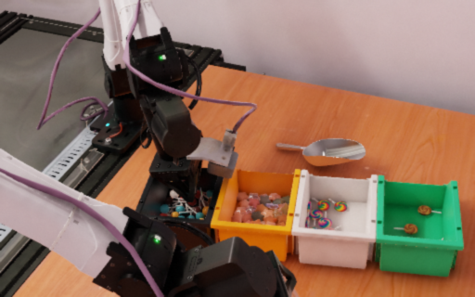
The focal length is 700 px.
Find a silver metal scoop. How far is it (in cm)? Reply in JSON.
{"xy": [332, 154], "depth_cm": 126.0}
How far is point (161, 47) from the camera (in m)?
1.013
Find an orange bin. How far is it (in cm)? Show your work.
Pixel: (280, 245)
Opposite edges: (215, 207), (294, 215)
Span in pixels = sqrt((294 - 215)**2 + (215 - 207)**2) = 79 px
Real span ~ 12.0 cm
Depth = focal length * real span / span in pixels = 700 * 12.0 / 79 = 106.3 cm
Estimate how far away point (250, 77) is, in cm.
150.0
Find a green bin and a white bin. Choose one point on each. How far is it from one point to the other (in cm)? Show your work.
Green bin: at (402, 213), depth ~ 114.7 cm
White bin: at (354, 227), depth ~ 112.6 cm
Difference across the image ~ 8.3 cm
Depth difference = 114.7 - 112.6 = 2.1 cm
Distance = sqrt(difference across the image**2 + depth difference**2) = sqrt(8.3**2 + 2.1**2) = 8.6 cm
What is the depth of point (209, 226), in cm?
104.8
